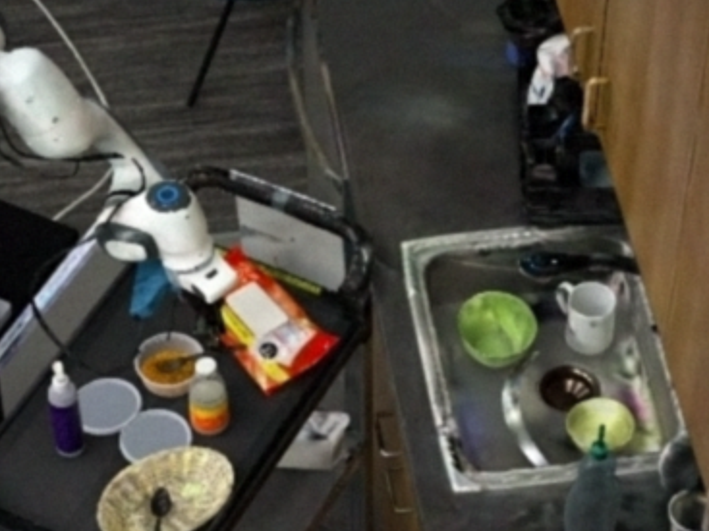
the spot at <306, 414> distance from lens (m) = 4.00
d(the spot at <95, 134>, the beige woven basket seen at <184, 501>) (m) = 0.62
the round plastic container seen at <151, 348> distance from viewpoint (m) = 4.05
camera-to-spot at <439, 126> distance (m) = 4.39
